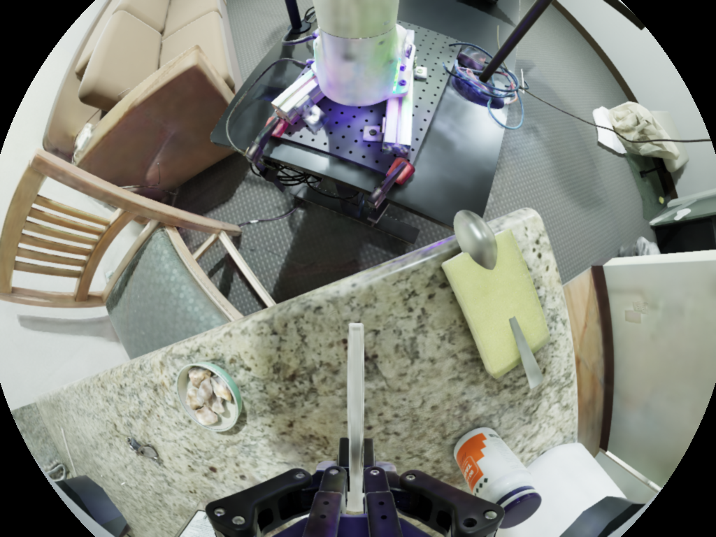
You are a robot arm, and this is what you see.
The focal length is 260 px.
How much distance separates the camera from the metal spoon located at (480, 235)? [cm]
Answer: Looking through the camera, the metal spoon located at (480, 235) is about 18.6cm away.
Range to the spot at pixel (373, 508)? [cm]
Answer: In this image, the depth of the spot at pixel (373, 508) is roughly 7.4cm.
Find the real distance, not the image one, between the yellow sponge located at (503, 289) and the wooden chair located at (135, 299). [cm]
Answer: The segment joining the yellow sponge located at (503, 289) and the wooden chair located at (135, 299) has a length of 83.0cm.
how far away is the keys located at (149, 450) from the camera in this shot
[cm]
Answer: The z-distance from the camera to the keys located at (149, 450) is 20.7cm.
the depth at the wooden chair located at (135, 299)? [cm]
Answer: From where the picture was taken, the wooden chair located at (135, 299) is about 54.1cm away.
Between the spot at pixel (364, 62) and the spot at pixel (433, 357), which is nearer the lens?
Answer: Between the spot at pixel (433, 357) and the spot at pixel (364, 62), the one more in the foreground is the spot at pixel (433, 357).
